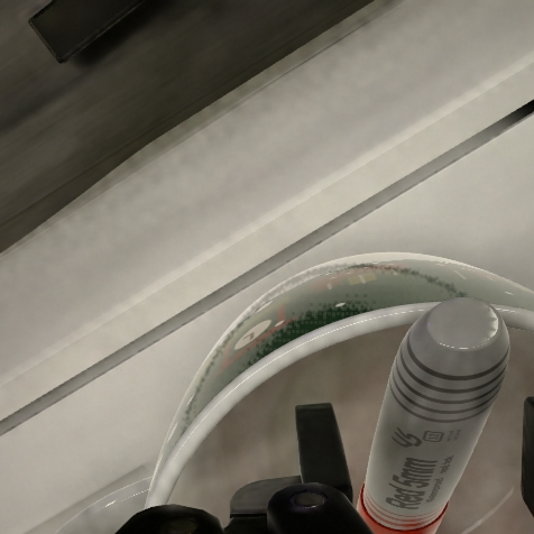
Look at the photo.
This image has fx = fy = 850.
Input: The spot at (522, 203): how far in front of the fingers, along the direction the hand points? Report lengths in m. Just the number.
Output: 0.081
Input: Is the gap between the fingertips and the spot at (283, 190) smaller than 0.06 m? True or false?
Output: false
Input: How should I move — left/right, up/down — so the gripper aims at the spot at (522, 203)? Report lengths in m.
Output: right by 0.042 / up by 0.036
